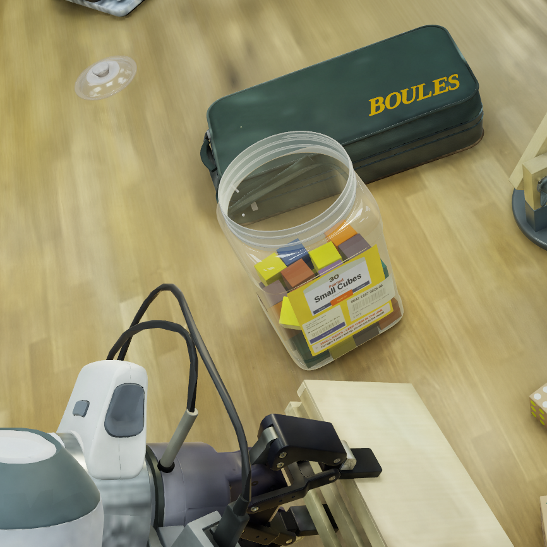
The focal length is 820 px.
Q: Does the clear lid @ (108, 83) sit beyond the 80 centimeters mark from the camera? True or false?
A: True.
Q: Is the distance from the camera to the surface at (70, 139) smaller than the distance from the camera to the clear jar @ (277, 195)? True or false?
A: False.
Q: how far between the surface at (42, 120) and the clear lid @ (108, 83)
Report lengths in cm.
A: 11
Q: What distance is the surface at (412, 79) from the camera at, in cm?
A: 88
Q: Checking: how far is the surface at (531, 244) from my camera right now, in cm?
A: 80
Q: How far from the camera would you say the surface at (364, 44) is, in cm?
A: 107
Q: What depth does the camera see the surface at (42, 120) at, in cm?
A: 116
